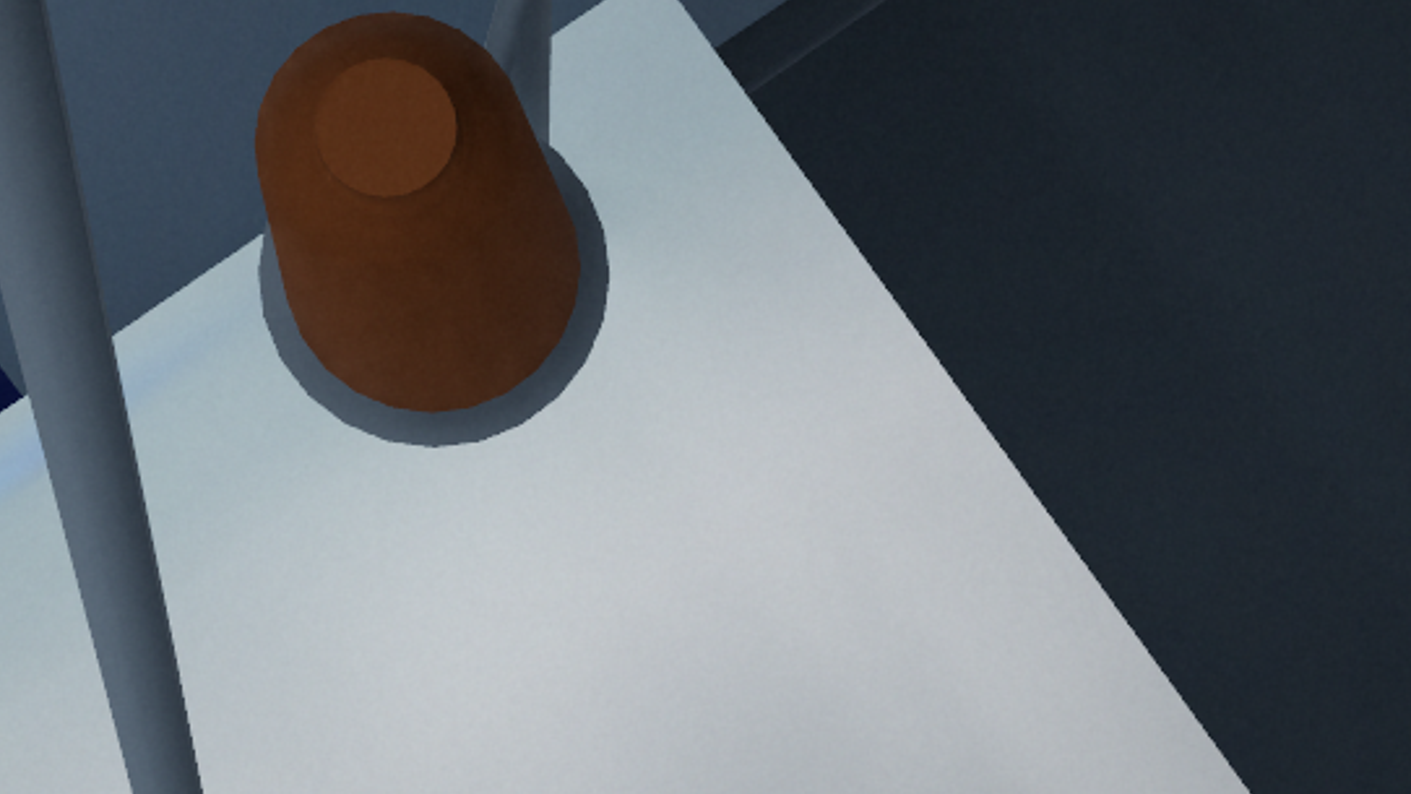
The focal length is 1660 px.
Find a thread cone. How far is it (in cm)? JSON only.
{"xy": [360, 157], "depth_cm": 25.8}
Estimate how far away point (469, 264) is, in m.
0.273
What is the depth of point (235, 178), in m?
0.773
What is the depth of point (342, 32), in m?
0.269
